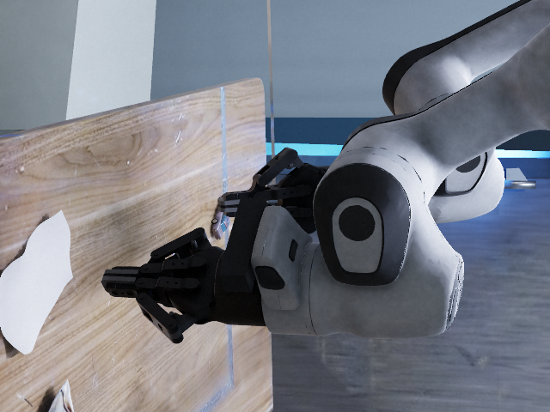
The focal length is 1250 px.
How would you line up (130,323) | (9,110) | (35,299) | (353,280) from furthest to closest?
(9,110), (130,323), (35,299), (353,280)

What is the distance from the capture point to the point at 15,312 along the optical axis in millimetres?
1274

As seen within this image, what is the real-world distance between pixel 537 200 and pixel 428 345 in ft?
1.618

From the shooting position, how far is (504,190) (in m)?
3.212

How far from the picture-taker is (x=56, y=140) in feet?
4.459

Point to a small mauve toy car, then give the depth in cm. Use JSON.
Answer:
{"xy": [223, 220], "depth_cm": 185.3}

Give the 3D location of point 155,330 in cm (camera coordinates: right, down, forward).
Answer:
(-15.8, 16.4, 164.9)

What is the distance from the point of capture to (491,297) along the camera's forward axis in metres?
3.274

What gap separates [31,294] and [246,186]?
2.446 feet

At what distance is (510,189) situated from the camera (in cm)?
320.8

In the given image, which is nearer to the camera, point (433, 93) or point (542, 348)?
point (433, 93)

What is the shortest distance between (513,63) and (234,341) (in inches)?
39.14

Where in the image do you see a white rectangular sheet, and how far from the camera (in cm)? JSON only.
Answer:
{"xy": [48, 275], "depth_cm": 133.5}

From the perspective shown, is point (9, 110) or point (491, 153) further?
point (9, 110)

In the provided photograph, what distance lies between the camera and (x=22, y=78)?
2.721 metres

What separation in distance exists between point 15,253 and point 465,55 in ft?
1.934

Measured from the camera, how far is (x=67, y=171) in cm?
138.7

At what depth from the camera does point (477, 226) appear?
3.250 meters

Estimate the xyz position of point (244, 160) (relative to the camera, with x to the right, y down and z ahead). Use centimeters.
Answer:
(-4.9, -7.2, 199.8)
